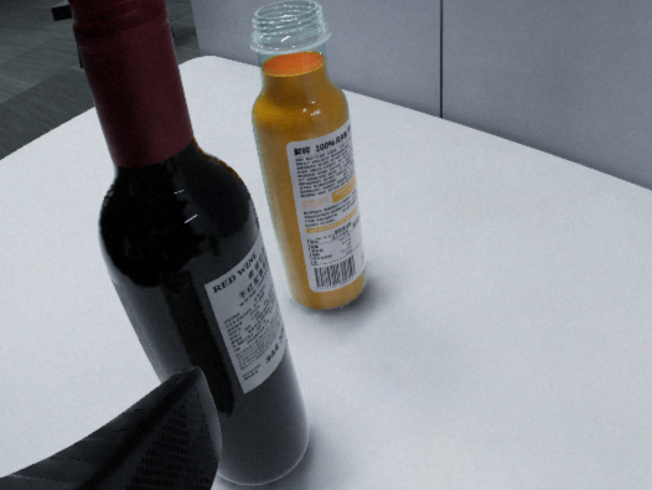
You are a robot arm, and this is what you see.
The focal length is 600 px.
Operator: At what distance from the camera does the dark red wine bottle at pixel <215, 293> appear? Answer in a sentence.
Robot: In camera coordinates, the dark red wine bottle at pixel <215, 293> has a depth of 0.207 metres.
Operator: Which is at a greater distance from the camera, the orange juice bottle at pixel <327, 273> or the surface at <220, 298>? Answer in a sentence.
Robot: Depth comparison of the orange juice bottle at pixel <327, 273> and the surface at <220, 298>: the farther is the orange juice bottle at pixel <327, 273>.
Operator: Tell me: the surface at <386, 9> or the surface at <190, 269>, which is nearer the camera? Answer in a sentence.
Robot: For the surface at <386, 9> versus the surface at <190, 269>, closer to the camera is the surface at <190, 269>.
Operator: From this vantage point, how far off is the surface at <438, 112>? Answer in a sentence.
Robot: Seen from the camera, the surface at <438, 112> lies at a depth of 0.573 metres.
